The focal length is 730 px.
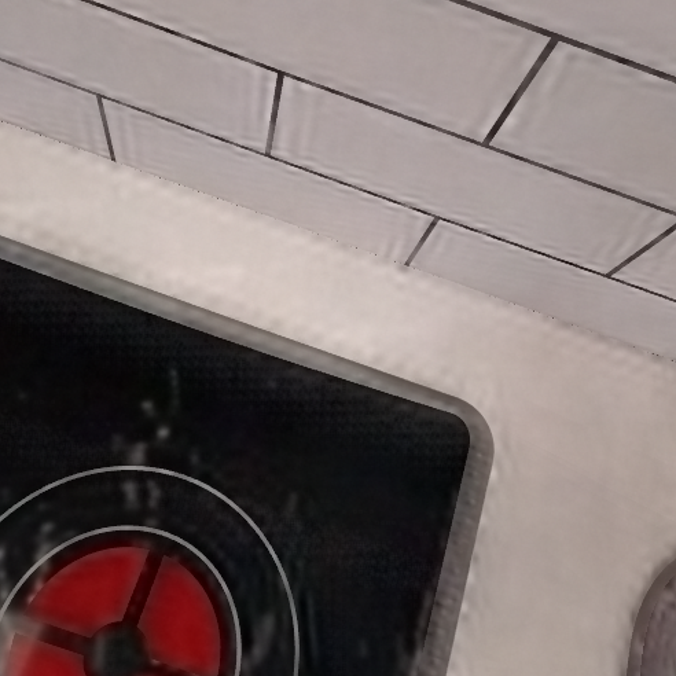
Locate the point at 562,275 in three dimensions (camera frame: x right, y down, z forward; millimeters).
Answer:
(64, -19, 209)

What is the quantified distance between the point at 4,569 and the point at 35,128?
12.9cm

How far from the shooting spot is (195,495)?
19.8 centimetres

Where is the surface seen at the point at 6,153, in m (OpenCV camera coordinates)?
(-0.103, -0.058, 0.221)

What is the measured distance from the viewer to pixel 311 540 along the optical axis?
20.0cm

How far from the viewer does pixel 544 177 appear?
16.9 centimetres

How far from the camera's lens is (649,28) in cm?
12.1

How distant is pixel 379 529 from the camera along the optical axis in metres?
0.204

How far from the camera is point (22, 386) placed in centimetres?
19.9

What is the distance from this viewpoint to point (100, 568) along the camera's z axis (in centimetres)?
18.9

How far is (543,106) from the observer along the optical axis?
0.481 feet

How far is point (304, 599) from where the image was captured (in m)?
0.195

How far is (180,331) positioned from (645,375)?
0.146 m

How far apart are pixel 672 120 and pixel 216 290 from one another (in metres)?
0.133

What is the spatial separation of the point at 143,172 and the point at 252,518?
11.1cm

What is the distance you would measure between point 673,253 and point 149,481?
148 mm

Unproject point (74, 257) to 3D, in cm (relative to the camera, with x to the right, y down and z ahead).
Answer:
(-7.9, -2.5, 21.5)
